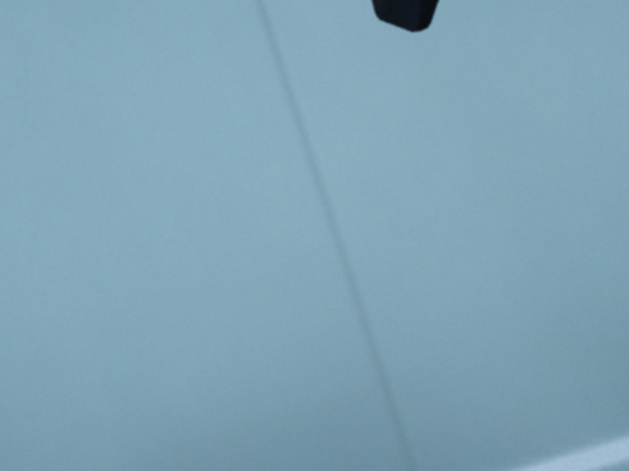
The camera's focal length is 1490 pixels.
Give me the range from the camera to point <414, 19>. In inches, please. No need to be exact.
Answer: About 10 in from the camera.
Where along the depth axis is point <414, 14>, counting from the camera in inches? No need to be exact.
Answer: Depth: 10 in.
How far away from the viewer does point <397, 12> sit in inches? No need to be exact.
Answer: Maybe 10 in.
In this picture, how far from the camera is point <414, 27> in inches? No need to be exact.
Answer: About 10 in from the camera.
